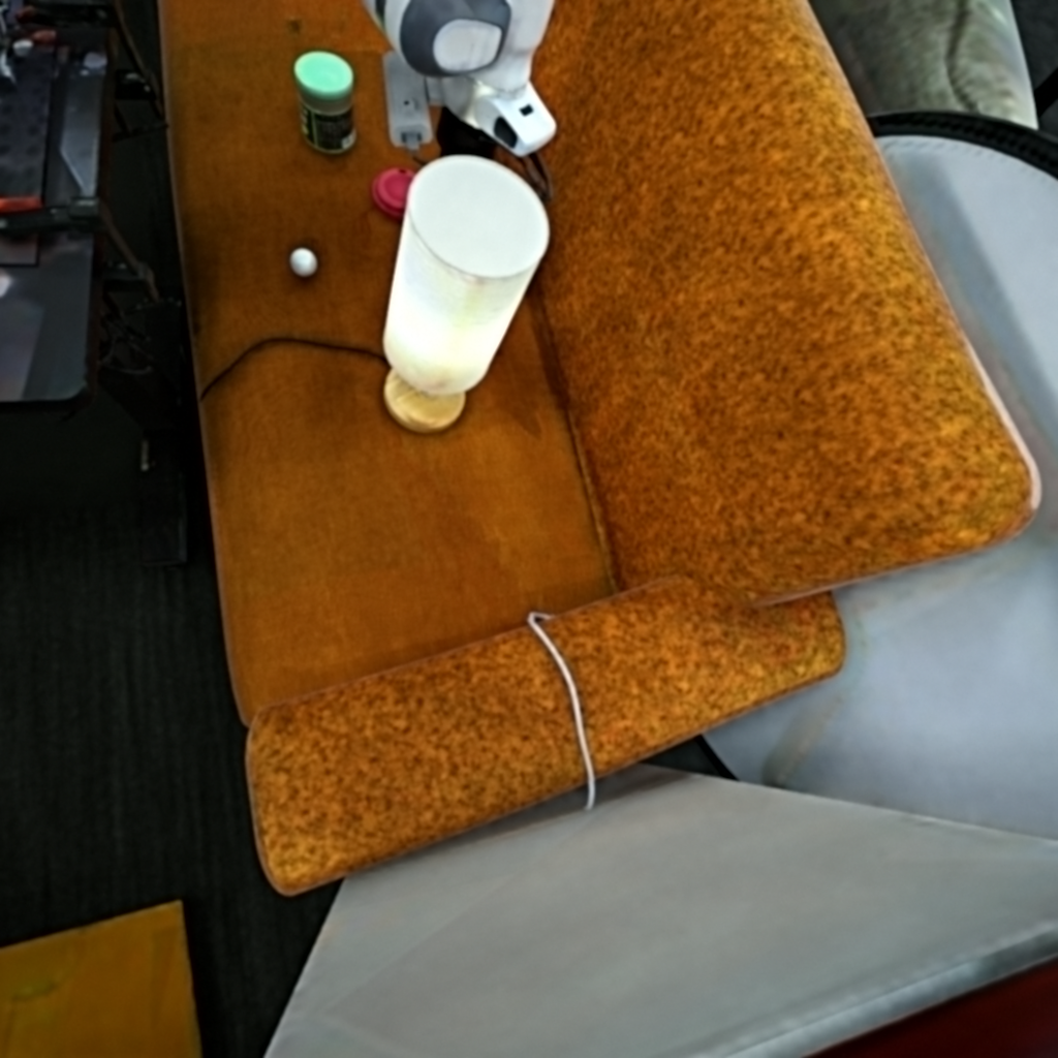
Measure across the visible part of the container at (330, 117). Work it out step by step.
Physical size ≈ 8.2 cm
Endpoints: (301, 119), (354, 116)
Size in the image = sqrt((354 - 301)^2 + (119 - 116)^2) = 53 px
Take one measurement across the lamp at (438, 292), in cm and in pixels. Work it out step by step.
Physical size ≈ 13.9 cm
Endpoints: (393, 285), (516, 306)
Size in the image = sqrt((516 - 393)^2 + (306 - 285)^2) = 125 px
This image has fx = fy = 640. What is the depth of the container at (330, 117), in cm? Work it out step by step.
Depth = focal length * physical size / size in the image = 640 * 8.2 / 53 = 99.0 cm
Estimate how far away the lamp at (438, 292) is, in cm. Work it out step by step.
Depth = focal length * physical size / size in the image = 640 * 13.9 / 125 = 71.2 cm
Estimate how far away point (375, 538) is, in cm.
91.9
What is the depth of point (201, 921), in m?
1.111
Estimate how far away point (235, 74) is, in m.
1.084
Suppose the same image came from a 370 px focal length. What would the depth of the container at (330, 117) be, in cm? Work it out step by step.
Depth = focal length * physical size / size in the image = 370 * 8.2 / 53 = 57.2 cm
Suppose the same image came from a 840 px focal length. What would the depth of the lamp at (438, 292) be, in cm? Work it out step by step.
Depth = focal length * physical size / size in the image = 840 * 13.9 / 125 = 93.4 cm
